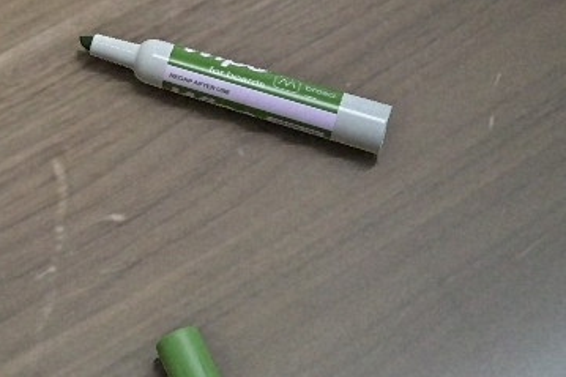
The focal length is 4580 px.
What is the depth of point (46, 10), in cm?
168.8
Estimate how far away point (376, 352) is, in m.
1.628
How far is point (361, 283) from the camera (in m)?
1.641
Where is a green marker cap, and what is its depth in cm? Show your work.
Pixel: (189, 352)
Endpoints: (164, 368), (206, 349)
Size in the image = √((206 − 164)² + (368 − 349)²) = 46 px
Actual size ≈ 1.6 cm
Depth = focal length × actual size / size in the image = 4580 × 1.6 / 46 = 159.3 cm
